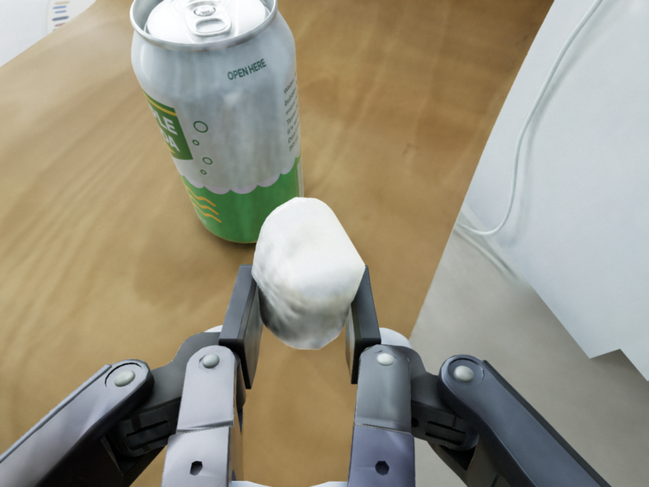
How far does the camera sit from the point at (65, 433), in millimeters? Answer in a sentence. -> It's roughly 82 mm from the lens.
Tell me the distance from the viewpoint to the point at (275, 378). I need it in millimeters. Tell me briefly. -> 196 mm, roughly.
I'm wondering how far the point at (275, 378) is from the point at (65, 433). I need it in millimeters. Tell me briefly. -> Approximately 120 mm.
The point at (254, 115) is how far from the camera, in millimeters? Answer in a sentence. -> I'd estimate 157 mm.
